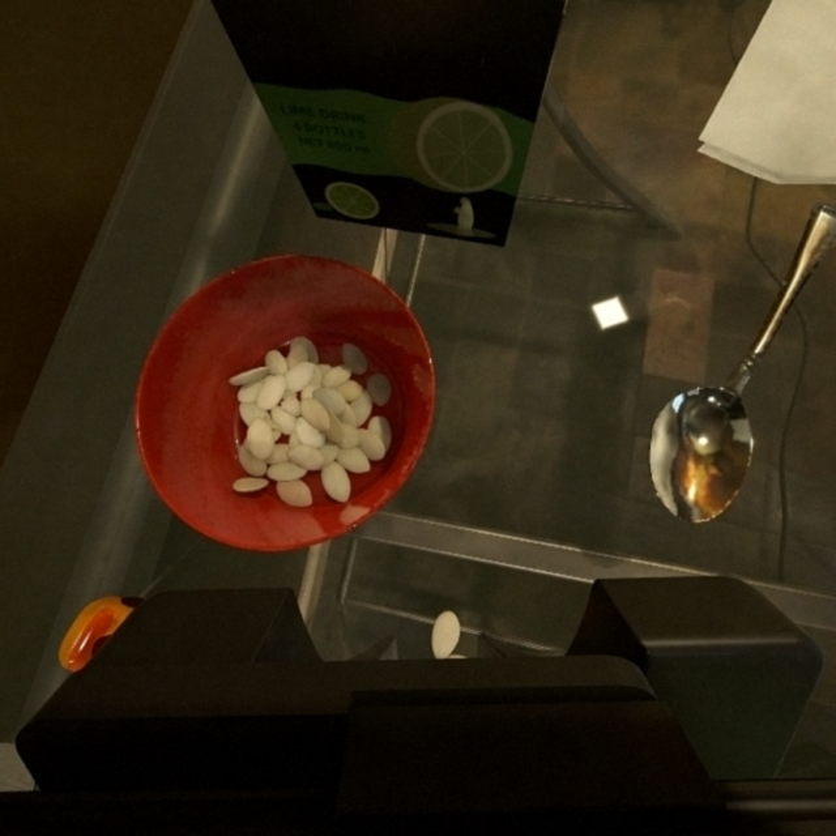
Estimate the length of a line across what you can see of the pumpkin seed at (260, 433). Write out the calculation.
Real size ≈ 2.1 cm
Edges: (260, 417), (260, 459)
Apparent size = 459 − 417 = 42 px
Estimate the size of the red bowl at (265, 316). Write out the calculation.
Real size ≈ 12.0 cm
Edges: (155, 489), (413, 317)
Apparent size = √((413 − 155)² + (489 − 317)²) = 310 px
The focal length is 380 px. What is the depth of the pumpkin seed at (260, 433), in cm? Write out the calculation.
Depth = focal length × real size / apparent size = 380 × 2.1 / 42 = 19.0 cm
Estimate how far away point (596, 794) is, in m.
0.029
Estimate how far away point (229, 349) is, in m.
0.184
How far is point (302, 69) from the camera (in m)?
0.137
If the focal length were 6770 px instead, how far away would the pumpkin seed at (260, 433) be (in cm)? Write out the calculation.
Depth = focal length × real size / apparent size = 6770 × 2.1 / 42 = 338.5 cm
